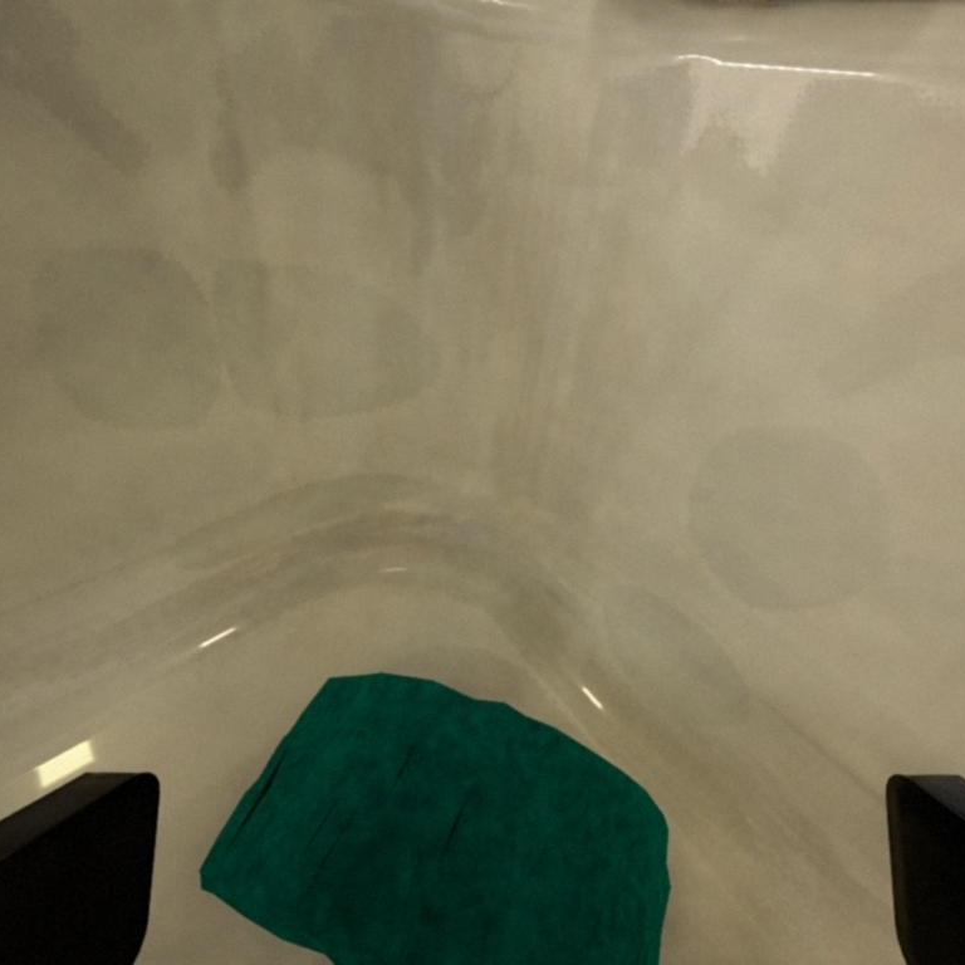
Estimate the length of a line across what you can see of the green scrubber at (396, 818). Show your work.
Actual size ≈ 8.4 cm
Endpoints: (228, 818), (664, 818)
Apparent size = 664 − 228 = 436 px
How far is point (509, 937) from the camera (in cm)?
6.1
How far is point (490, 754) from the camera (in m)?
0.076
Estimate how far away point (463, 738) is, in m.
0.077
